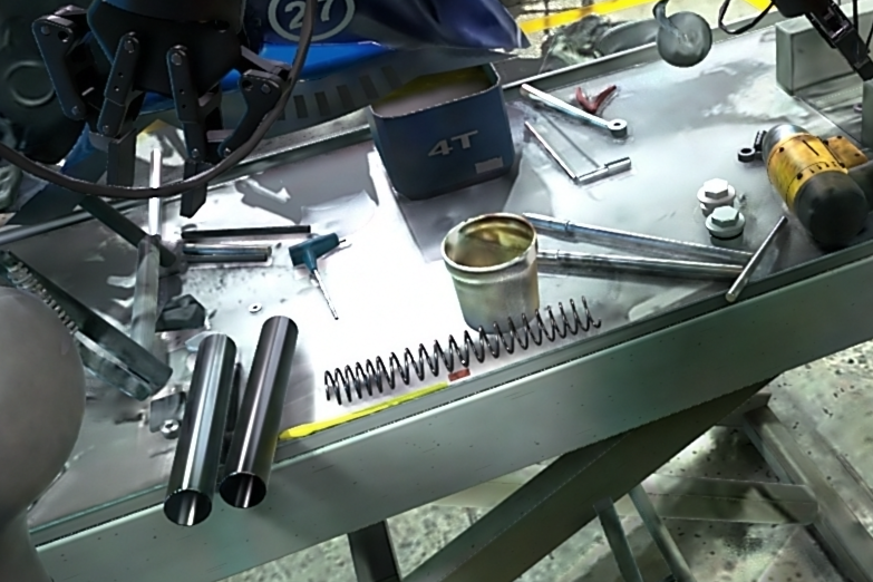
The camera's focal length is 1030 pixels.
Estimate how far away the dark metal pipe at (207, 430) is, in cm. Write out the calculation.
Physical span ≈ 3.6 cm
Opposite edges: (180, 425), (223, 434)
Apparent span = √((223 − 180)² + (434 − 425)²) = 44 px
Depth = focal length × physical span ÷ apparent span = 1030 × 3.6 ÷ 44 = 84.3 cm
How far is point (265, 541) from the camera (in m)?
0.919
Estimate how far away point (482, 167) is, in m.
1.220
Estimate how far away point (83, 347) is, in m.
0.880
